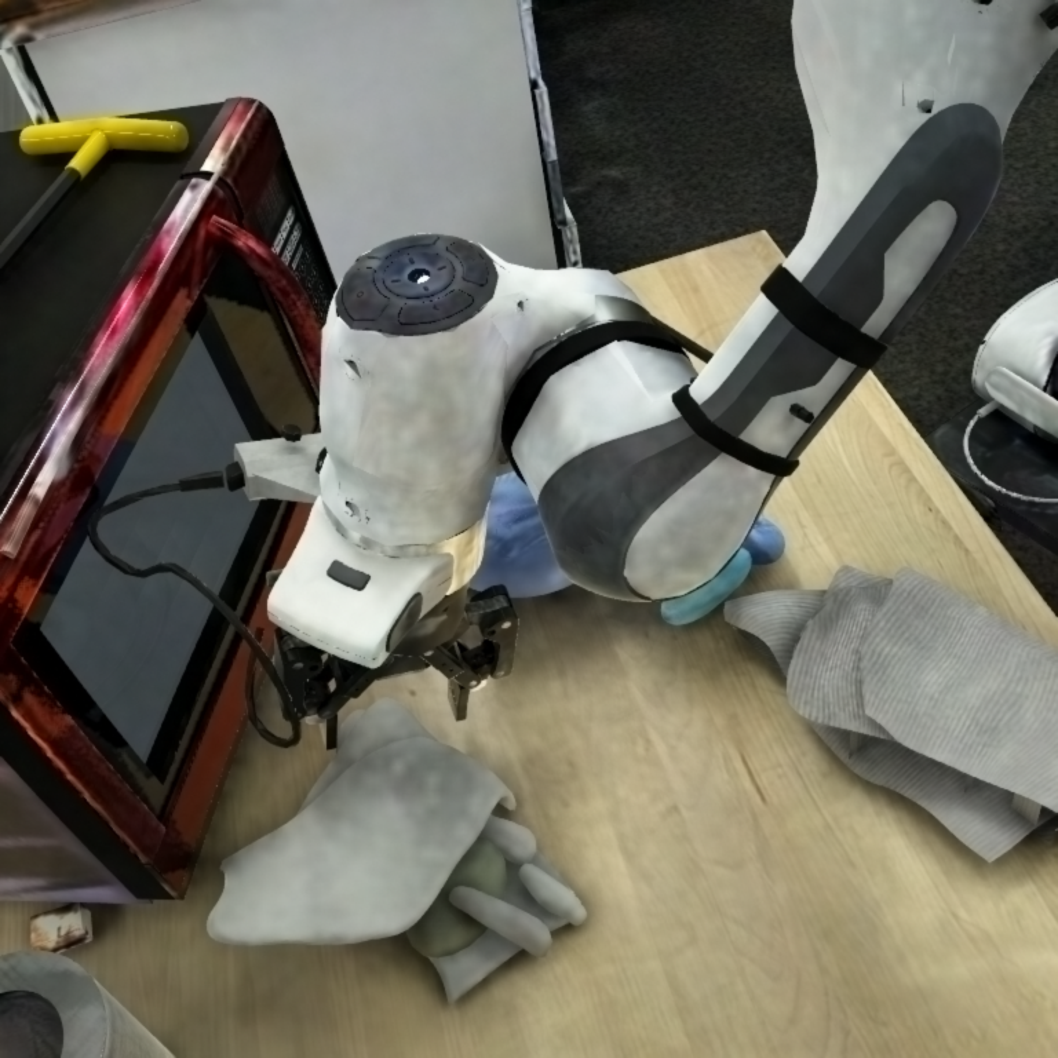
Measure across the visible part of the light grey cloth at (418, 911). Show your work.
Real size ≈ 15.1 cm
Edge pixels: (300, 809), (490, 973)
Size in pixels = √((490 - 300)² + (973 - 809)²) = 251 px
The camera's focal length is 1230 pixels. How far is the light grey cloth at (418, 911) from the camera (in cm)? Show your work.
Distance from the camera = focal length × real size / size in pixels = 1230 × 15.1 / 251 = 74.0 cm
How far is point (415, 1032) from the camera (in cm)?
68.4
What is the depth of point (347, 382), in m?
0.537
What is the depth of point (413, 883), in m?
0.674
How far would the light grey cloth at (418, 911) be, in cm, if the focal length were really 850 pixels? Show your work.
Distance from the camera = focal length × real size / size in pixels = 850 × 15.1 / 251 = 51.1 cm
